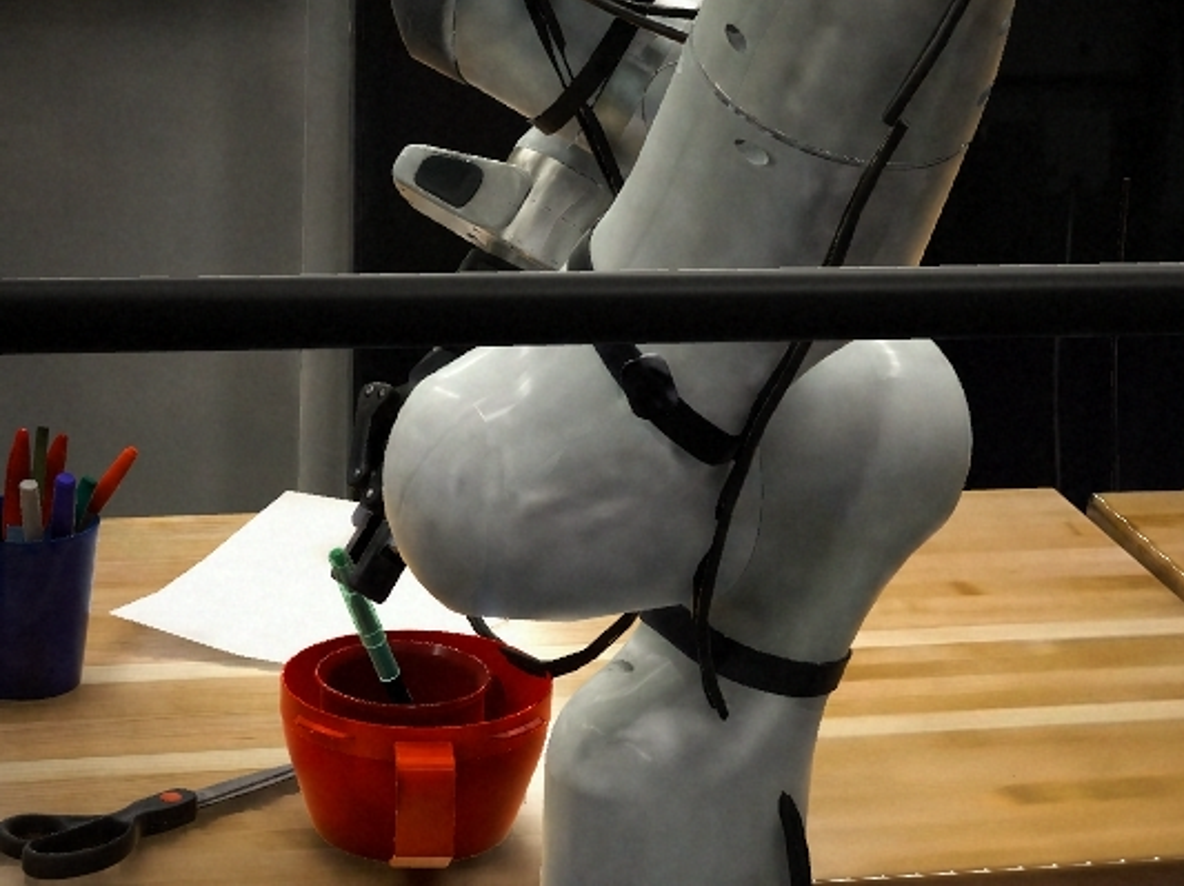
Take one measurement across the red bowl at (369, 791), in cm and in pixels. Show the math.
True size ≈ 12.7 cm
Opposite edges: (287, 748), (544, 748)
Apparent size = 544 − 287 = 257 px
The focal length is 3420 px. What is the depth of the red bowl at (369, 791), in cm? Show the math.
Distance from the camera = focal length × true size / apparent size = 3420 × 12.7 / 257 = 169.0 cm
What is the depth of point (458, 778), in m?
1.661
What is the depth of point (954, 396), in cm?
138.9
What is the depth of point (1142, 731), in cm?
191.9
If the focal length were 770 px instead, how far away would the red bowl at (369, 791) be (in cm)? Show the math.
Distance from the camera = focal length × true size / apparent size = 770 × 12.7 / 257 = 38.1 cm
